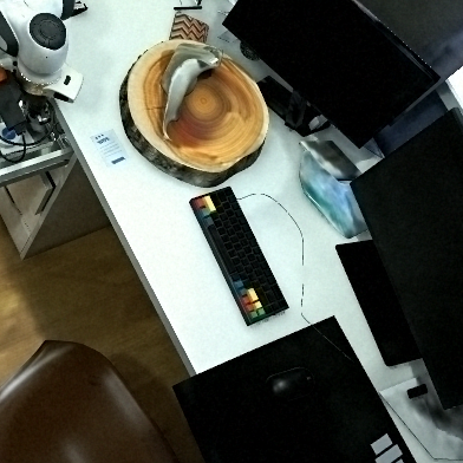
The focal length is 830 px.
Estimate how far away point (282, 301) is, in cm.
180.3
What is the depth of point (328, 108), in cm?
194.0
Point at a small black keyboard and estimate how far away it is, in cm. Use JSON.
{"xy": [242, 250], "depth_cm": 181.6}
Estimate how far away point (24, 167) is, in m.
1.807
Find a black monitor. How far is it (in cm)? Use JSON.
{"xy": [439, 276], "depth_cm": 176.8}
